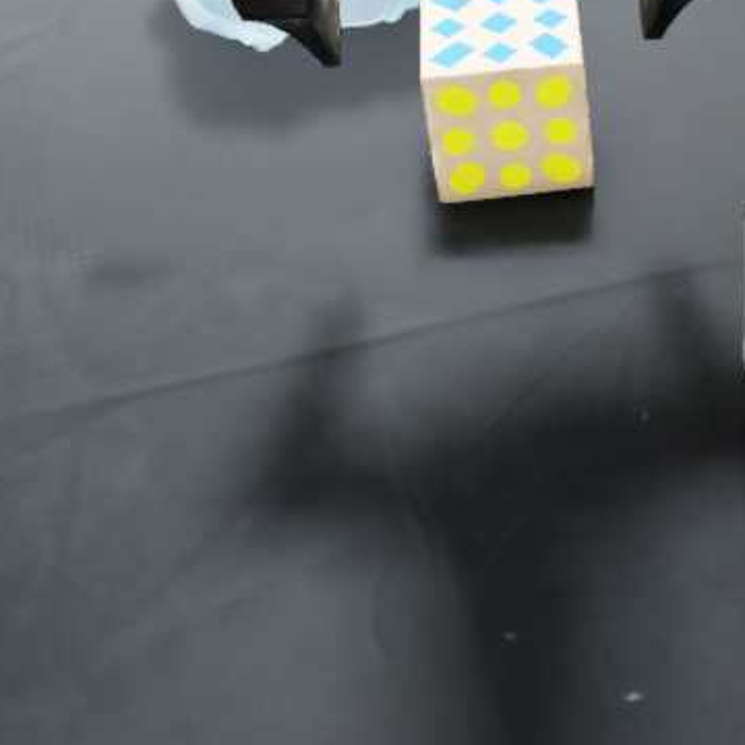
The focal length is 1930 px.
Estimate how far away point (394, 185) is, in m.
0.71
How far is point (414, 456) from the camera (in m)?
0.61
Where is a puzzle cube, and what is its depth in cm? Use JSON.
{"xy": [520, 133], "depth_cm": 67.9}
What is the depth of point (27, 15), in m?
0.81
